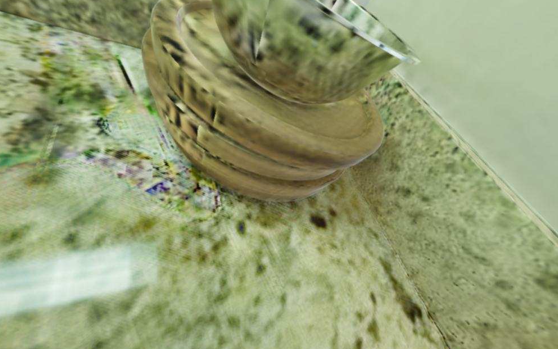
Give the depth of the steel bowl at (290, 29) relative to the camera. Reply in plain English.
I'd estimate 8.5 cm.
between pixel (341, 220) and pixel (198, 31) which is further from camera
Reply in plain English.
Farther: pixel (341, 220)
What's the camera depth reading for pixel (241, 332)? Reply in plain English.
About 11.6 cm.
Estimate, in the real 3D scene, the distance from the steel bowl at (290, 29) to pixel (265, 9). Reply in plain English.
My estimate is 1.2 cm.
